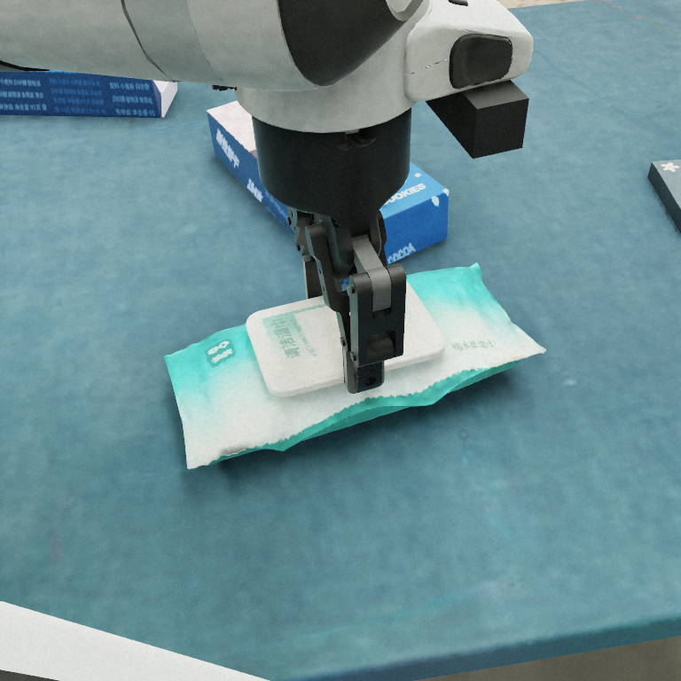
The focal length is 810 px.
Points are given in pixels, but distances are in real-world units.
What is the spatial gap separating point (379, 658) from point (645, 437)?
207 millimetres

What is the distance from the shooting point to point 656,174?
646 mm

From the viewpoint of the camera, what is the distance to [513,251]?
0.61m

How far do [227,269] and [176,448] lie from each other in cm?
16.8

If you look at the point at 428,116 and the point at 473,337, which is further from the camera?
the point at 428,116

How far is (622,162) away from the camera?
0.68 meters

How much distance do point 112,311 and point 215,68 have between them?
0.37 m

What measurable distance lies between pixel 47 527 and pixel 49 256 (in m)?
0.25

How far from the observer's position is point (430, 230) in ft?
1.98

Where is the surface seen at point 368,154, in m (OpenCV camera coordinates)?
(0.012, -0.082, 0.358)

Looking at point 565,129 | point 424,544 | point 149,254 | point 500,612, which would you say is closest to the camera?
point 500,612

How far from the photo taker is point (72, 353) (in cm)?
54.8

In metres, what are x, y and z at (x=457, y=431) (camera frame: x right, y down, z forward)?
(0.070, 0.055, 0.487)

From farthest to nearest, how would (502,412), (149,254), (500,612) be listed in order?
(149,254)
(502,412)
(500,612)

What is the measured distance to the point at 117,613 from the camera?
16.24 inches

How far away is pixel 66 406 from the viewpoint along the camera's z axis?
0.51m

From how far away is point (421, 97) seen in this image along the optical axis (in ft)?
1.13

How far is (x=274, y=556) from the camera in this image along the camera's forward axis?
17.00 inches

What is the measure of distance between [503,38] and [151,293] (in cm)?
33.4

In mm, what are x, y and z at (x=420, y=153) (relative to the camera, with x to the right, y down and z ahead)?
(70, -163, 707)

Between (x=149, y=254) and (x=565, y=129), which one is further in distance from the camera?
(x=565, y=129)

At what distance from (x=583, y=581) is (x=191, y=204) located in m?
0.42
